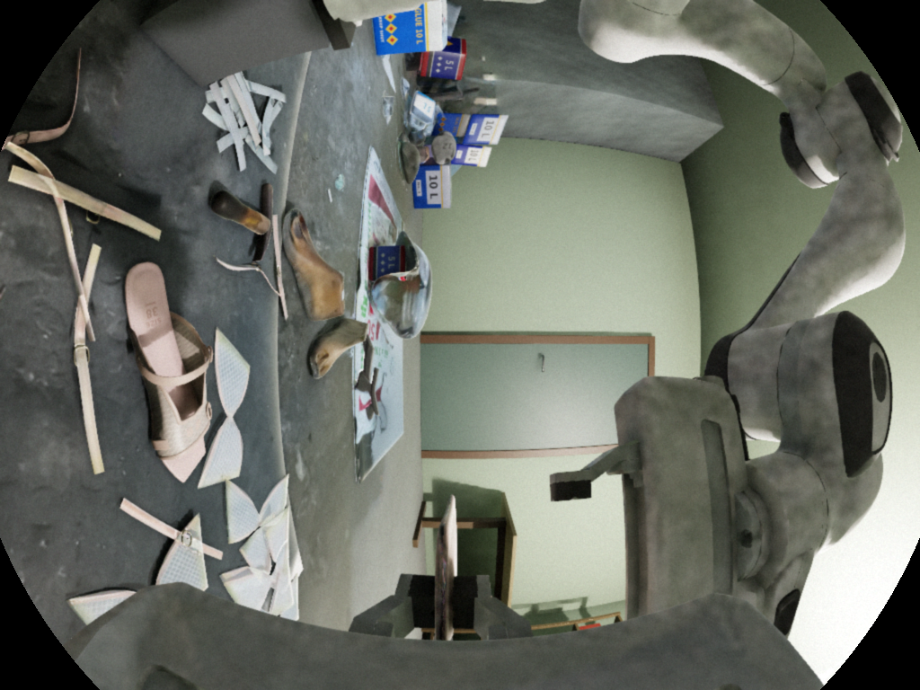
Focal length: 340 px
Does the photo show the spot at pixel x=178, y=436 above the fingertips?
yes
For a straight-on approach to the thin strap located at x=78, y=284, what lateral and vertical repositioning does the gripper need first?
left 0.319 meters; up 0.154 meters
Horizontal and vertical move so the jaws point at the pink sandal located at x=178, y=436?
left 0.294 meters; up 0.009 meters
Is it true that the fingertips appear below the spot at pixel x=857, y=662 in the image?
no
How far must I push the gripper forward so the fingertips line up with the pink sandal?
about 0.151 meters
